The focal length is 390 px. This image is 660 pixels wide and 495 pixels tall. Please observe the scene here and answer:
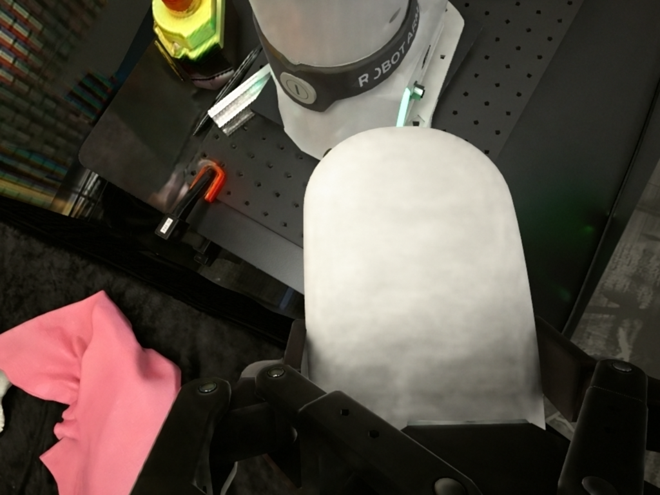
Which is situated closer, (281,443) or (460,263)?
(281,443)

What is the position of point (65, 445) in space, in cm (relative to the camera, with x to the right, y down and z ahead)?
(-28.5, 21.3, 41.5)

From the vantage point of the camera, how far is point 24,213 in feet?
1.779

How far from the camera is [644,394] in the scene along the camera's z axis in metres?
0.098

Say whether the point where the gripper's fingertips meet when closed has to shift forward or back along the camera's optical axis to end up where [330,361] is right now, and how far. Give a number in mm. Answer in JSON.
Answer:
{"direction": "back", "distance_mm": 37}

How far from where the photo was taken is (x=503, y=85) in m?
0.430

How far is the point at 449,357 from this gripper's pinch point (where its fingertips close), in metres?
0.040

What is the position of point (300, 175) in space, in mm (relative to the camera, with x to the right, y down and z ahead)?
(-33, -81, 436)

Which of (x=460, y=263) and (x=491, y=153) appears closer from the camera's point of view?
(x=460, y=263)

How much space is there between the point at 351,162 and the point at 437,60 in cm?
31.2

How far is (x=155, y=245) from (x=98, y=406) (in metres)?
1.107

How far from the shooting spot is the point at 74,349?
0.419 meters

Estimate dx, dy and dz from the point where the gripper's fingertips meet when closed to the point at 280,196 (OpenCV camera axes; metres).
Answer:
(-0.090, -0.091, 0.265)

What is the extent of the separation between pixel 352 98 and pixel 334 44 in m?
0.065

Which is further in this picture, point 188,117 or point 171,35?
point 188,117

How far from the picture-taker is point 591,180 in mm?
416

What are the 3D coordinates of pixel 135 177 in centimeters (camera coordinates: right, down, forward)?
(-23.9, -8.6, 47.2)

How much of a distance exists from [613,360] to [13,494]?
1.869 feet

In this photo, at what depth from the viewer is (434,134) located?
0.528ft

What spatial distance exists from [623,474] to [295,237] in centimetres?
37.0

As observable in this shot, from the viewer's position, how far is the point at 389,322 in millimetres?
131

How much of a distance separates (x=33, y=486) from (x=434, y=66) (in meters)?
0.618

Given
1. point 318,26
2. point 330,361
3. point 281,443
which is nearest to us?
point 281,443

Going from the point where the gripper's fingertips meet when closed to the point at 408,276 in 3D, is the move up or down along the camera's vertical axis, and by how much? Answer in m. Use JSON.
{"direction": "up", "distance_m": 0.024}

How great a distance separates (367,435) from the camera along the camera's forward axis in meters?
0.080

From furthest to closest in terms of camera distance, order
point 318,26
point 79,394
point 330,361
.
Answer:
point 79,394
point 318,26
point 330,361

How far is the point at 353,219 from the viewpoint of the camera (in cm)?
14.3
